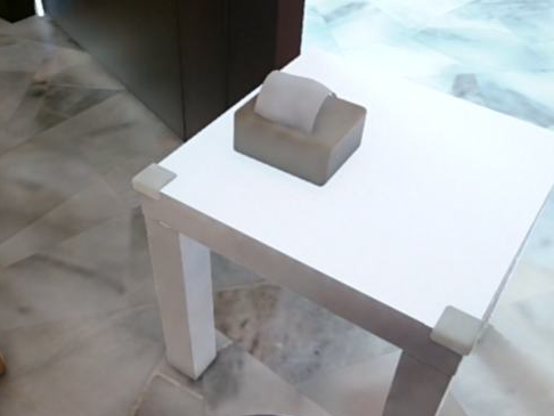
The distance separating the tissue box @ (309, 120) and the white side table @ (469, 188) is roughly 7.1 in.
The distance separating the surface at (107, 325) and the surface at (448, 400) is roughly 19.4 in.
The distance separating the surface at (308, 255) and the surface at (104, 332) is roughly 17.9 in.
